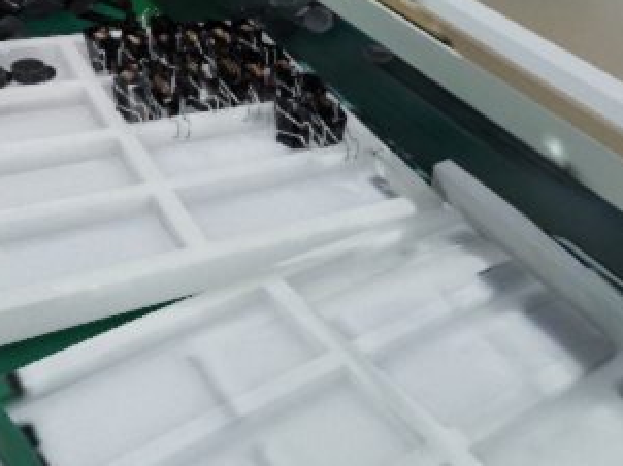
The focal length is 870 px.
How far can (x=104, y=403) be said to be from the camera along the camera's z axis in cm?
62.4

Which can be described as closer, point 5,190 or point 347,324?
point 347,324

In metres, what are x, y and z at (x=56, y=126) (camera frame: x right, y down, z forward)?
(-0.254, -0.109, 0.923)

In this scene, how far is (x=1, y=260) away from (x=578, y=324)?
1.564 feet

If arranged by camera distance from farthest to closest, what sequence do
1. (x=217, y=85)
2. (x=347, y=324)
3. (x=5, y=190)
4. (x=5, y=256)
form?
(x=217, y=85), (x=5, y=190), (x=5, y=256), (x=347, y=324)

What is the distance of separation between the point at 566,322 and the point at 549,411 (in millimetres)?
107

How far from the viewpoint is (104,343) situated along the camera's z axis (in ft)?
2.12

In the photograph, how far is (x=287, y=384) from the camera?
0.62 m

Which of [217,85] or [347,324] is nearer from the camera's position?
[347,324]

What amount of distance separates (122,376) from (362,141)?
1.213 feet

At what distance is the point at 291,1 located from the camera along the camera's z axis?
1277 millimetres

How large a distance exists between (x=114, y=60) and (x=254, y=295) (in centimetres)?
37.1

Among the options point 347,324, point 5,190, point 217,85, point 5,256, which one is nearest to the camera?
point 347,324

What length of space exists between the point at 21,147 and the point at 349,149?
306 mm

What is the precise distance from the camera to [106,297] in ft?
2.30

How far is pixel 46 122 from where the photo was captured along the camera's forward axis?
928mm

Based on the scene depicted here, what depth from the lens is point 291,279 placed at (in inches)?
28.56

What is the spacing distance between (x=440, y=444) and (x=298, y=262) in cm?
21.4

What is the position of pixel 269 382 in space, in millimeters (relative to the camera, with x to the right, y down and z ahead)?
(-28, 104, 622)

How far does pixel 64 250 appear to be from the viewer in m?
0.76

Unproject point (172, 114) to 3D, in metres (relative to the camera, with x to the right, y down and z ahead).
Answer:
(-0.141, -0.123, 0.922)

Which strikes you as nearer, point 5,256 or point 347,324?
point 347,324

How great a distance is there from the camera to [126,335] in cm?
65.4
